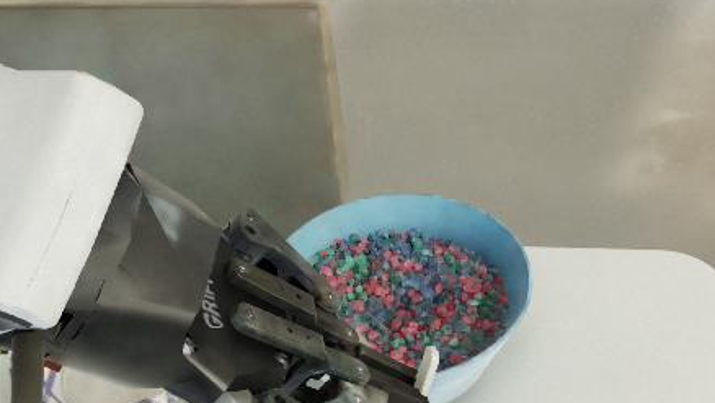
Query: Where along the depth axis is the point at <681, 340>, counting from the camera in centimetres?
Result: From the lens, the point at <681, 340> is about 60.0 centimetres away.
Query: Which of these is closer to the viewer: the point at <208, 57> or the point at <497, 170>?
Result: From the camera's viewpoint, the closer of the point at <208, 57> and the point at <497, 170> is the point at <208, 57>.
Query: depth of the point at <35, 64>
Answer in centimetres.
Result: The point at <35, 64> is at a depth of 97.0 centimetres.
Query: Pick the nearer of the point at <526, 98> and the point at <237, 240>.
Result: When the point at <526, 98> and the point at <237, 240> are compared by distance to the camera, the closer is the point at <237, 240>.
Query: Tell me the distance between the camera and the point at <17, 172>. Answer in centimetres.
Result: The depth of the point at <17, 172> is 21.6 centimetres.
